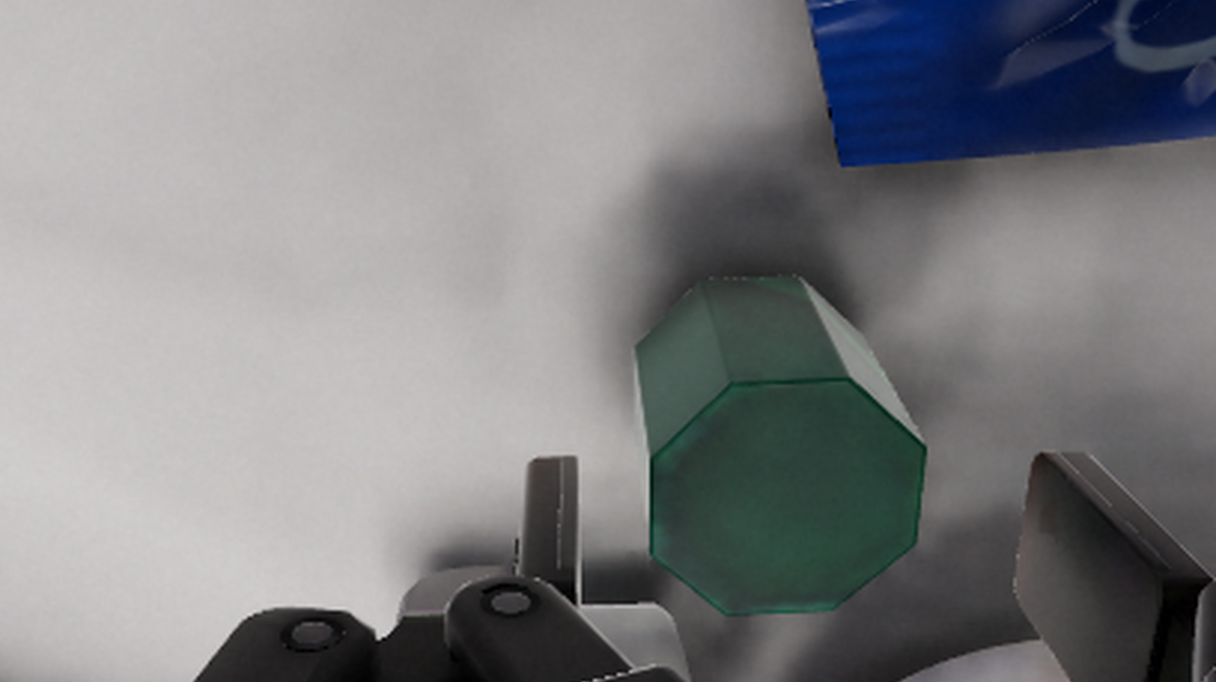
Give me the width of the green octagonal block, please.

3.9 cm

